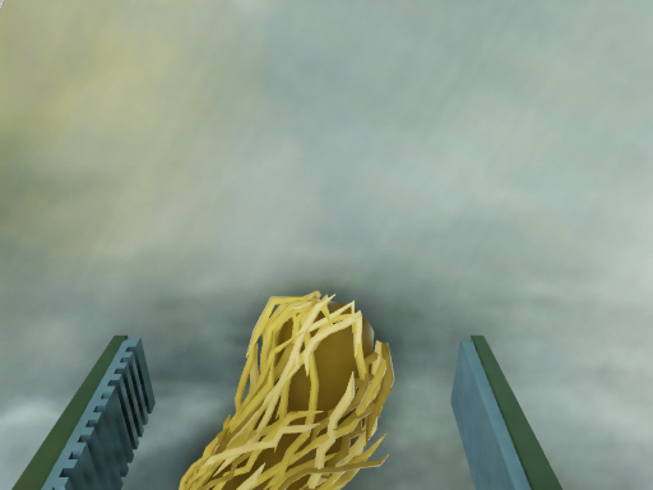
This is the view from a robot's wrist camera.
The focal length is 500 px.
<question>Which one is closer to the lens, the spot at pixel <496, 444> or the spot at pixel <281, 411>, in this image? Tell me briefly.</question>
<answer>Pretty sure it's the spot at pixel <496, 444>.</answer>
<question>Checking: how far is the spot at pixel <262, 363> from my camera right now? No need to be exact. Tell me briefly.</question>
<answer>About 0.15 metres from the camera.</answer>
<question>Can you tell how far the spot at pixel <329, 343> is from the camera? No need to be exact. Tell me briefly.</question>
<answer>About 0.15 metres.</answer>
<question>distance camera the spot at pixel <524, 429>
No need to be exact. Tell me briefly.</question>
<answer>Maybe 0.11 metres.</answer>
<question>does the spot at pixel <260, 417> sit further than 0.3 metres away from the lens
Yes or no?</question>
<answer>no</answer>
